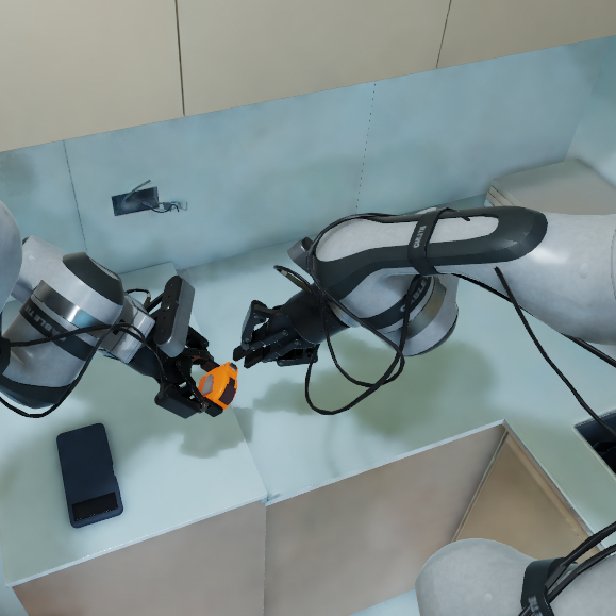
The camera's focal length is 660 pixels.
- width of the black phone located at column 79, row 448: 3.1 inches.
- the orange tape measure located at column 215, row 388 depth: 37.5 inches.
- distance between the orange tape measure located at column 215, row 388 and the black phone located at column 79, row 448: 11.0 inches.
